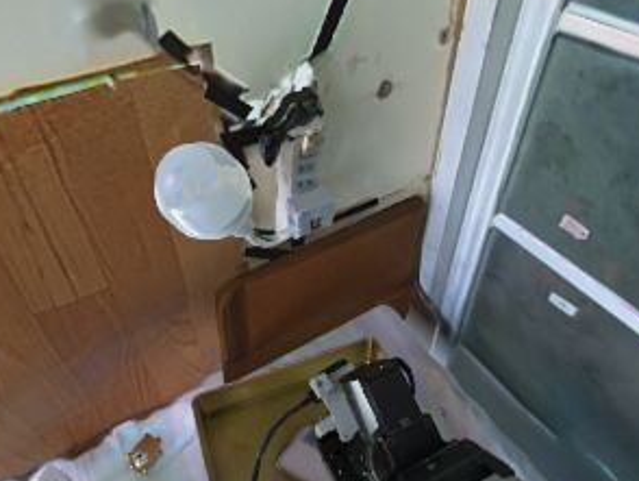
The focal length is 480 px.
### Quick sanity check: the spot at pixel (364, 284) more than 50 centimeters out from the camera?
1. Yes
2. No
1

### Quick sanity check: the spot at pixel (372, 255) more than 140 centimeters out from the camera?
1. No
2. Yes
1

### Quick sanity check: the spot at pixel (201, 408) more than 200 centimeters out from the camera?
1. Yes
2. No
2

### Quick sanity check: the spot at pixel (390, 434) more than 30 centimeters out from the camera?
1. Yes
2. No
1

